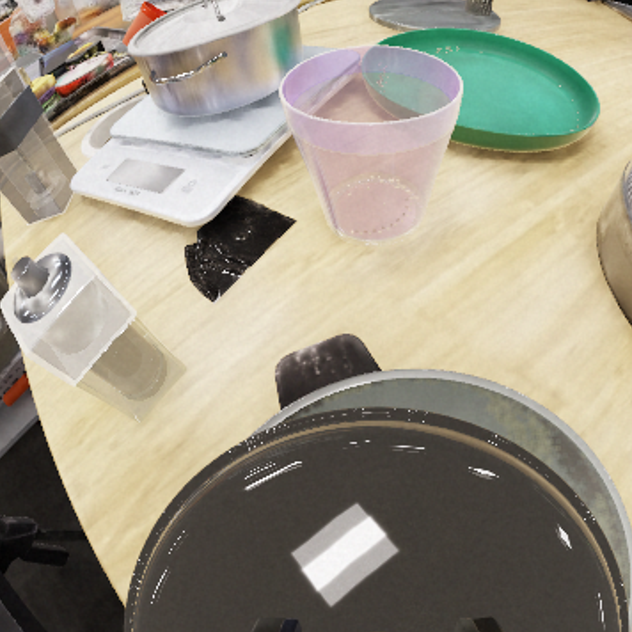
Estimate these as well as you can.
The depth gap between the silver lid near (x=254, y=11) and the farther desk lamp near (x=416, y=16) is 14 centimetres.
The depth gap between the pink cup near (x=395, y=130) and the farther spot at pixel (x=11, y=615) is 6 centimetres.
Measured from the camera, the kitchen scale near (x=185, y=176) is 24 centimetres away.
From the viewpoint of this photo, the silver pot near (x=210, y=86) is 23 centimetres away.
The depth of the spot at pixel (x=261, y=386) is 18 centimetres.
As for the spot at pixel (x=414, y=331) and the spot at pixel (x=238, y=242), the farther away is the spot at pixel (x=238, y=242).
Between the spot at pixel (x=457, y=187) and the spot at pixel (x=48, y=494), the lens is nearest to the spot at pixel (x=457, y=187).
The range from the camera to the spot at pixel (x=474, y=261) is 20 centimetres.
